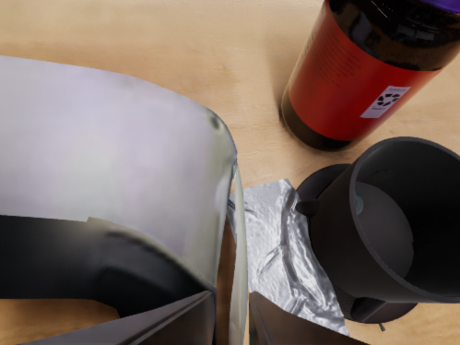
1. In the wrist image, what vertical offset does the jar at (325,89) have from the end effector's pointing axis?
Up by 0.051 m
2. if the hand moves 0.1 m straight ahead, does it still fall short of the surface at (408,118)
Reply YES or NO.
YES
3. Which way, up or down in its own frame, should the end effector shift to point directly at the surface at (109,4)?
Up
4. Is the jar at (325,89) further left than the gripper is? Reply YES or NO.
NO
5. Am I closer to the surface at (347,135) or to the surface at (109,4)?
The surface at (347,135)
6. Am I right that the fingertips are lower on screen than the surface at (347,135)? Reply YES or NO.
YES
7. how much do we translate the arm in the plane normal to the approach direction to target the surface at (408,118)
Right by 0.139 m and up by 0.014 m
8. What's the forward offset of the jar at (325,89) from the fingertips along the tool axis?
0.096 m
